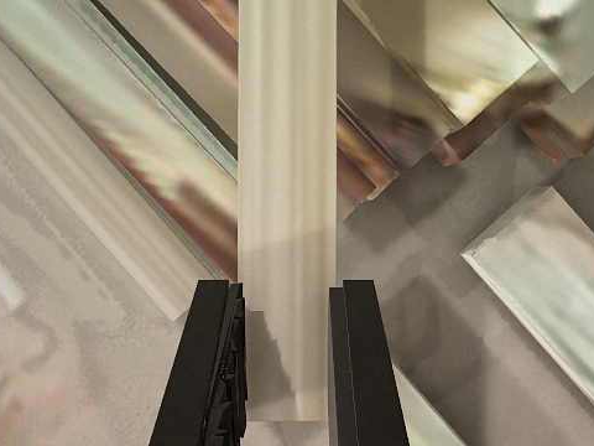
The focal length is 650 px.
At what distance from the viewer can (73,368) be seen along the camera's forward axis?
25.5 cm

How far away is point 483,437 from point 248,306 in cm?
15.3

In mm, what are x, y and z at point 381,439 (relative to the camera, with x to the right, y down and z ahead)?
(13, 33, 100)

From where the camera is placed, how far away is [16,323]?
0.256m

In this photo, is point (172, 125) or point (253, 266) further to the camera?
point (172, 125)

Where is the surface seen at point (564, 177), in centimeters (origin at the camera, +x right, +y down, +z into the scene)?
(10.4, -1.8, 25.3)

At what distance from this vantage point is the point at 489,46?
0.638ft

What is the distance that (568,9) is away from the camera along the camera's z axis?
0.194 m

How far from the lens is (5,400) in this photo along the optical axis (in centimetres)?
25.6

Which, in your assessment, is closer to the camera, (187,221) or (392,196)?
(187,221)

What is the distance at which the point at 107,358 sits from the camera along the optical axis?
0.255 m

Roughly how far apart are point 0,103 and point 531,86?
16.6cm

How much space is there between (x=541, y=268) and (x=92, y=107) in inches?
6.33

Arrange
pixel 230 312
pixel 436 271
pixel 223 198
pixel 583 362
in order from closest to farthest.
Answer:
pixel 230 312 < pixel 223 198 < pixel 583 362 < pixel 436 271

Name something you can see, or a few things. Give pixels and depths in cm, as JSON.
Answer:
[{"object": "slat", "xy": [201, 202], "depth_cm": 18.5}]

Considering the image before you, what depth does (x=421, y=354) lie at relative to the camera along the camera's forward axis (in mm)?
254

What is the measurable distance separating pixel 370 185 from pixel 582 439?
140mm

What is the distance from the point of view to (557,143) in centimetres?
23.3
